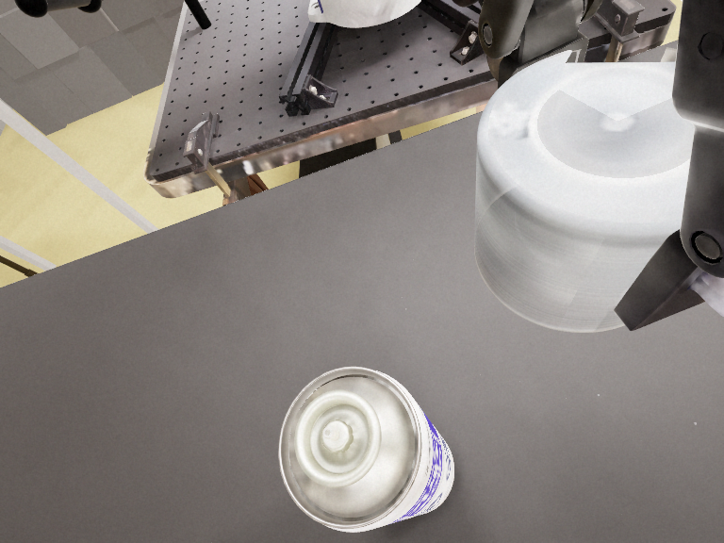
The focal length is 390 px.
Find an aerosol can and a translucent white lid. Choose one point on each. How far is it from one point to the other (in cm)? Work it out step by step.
Aerosol can: pixel (367, 445), depth ≈ 14.1 cm
Translucent white lid: pixel (578, 238), depth ≈ 7.7 cm
Offset in the image plane ≈ 8.1 cm
Depth offset = 14.1 − 7.7 = 6.4 cm
Total distance = √(offset in the image plane² + depth offset²) = √(8.1² + 6.4²) = 10.3 cm
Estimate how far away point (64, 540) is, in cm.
33.5
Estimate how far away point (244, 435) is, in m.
0.337
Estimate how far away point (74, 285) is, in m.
0.491
